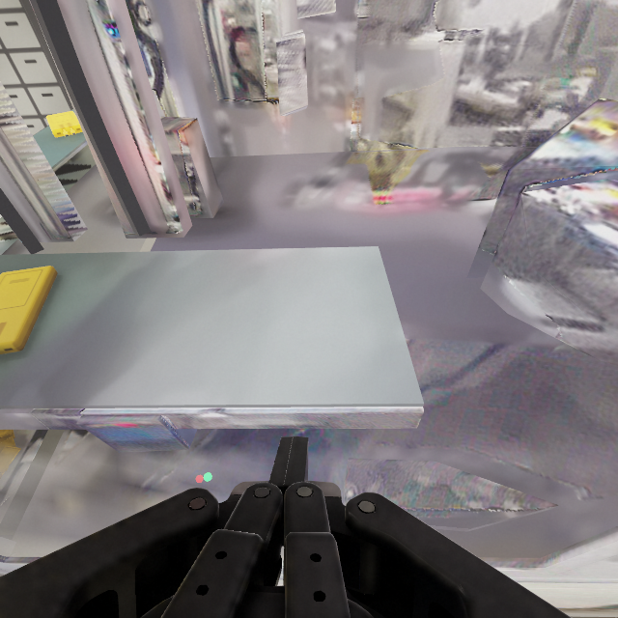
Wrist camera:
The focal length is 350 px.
### How far does point [185, 592] sit from point [325, 512], in millimeters?
41

### When you look at this picture and think about how far things are from the camera, which would you say is nearer, point [185, 592] or point [359, 571]?
point [185, 592]

### Tell which is farther away: point [388, 616] or point [337, 617].
point [388, 616]

### Quick one: how much further out is point [325, 512] than point [79, 579], in millimeters?
21

### Let me know the depth of point [337, 567]. Give it in millimeters.
74

